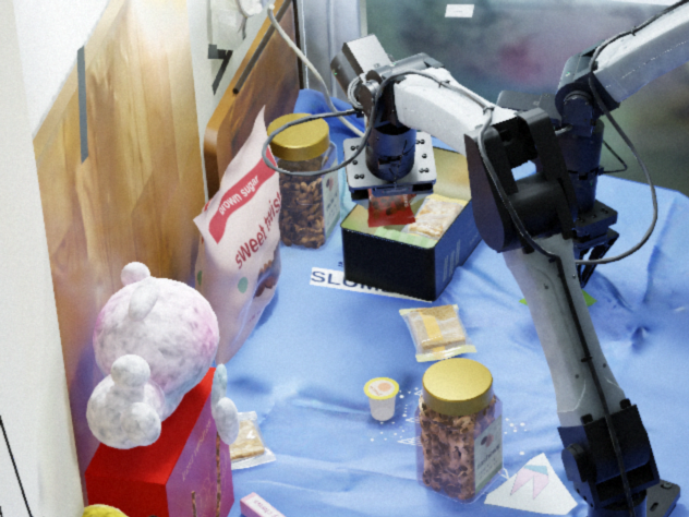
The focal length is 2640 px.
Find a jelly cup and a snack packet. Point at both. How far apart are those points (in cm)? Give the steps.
Jelly cup: at (378, 401), depth ≈ 297.7 cm
Snack packet: at (448, 336), depth ≈ 307.9 cm
Offset across the image ≈ 10.8 cm
Depth offset = 307.9 - 297.7 = 10.2 cm
Straight-line distance = √(offset across the image² + depth offset²) = √(10.8² + 10.2²) = 14.9 cm
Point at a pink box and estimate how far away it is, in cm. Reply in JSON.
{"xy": [261, 514], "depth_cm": 284.6}
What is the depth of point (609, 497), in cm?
273.8
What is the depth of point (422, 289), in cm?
316.7
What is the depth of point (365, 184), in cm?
302.3
